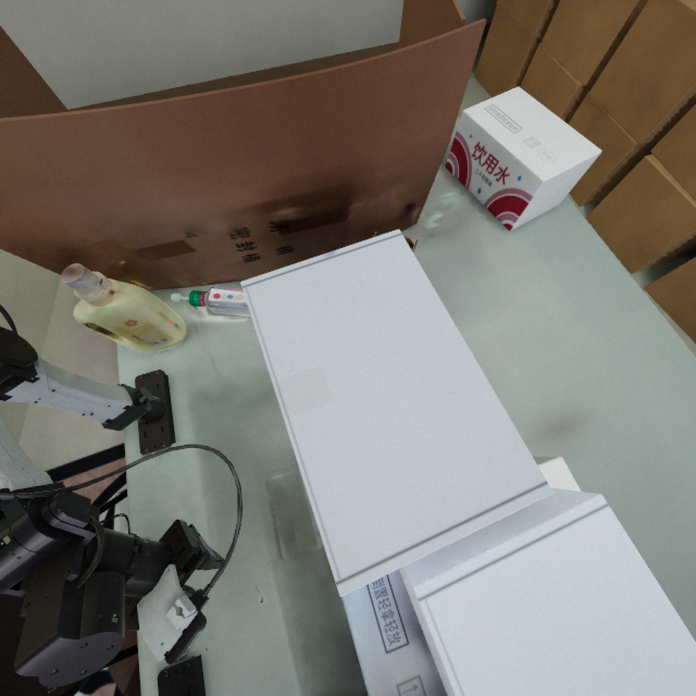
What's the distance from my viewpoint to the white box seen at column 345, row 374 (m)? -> 0.34
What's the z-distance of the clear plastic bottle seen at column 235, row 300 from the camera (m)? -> 0.80
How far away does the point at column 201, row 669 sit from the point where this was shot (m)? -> 0.58
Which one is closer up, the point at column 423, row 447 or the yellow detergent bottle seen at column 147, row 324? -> point at column 423, row 447
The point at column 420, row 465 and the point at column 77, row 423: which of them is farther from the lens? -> point at column 77, row 423
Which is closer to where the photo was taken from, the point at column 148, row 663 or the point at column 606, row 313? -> point at column 148, row 663
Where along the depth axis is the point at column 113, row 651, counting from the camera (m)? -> 0.28
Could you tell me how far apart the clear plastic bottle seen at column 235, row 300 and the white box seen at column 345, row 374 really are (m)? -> 0.57
